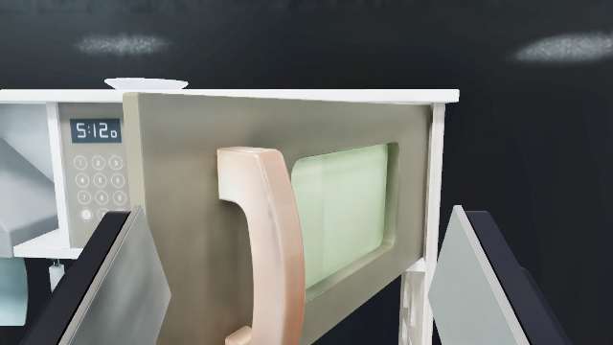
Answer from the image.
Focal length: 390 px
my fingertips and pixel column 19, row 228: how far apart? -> 0.359 metres
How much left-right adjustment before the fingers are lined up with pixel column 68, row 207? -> Left: 0.205 metres
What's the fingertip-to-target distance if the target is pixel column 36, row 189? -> 0.410 metres
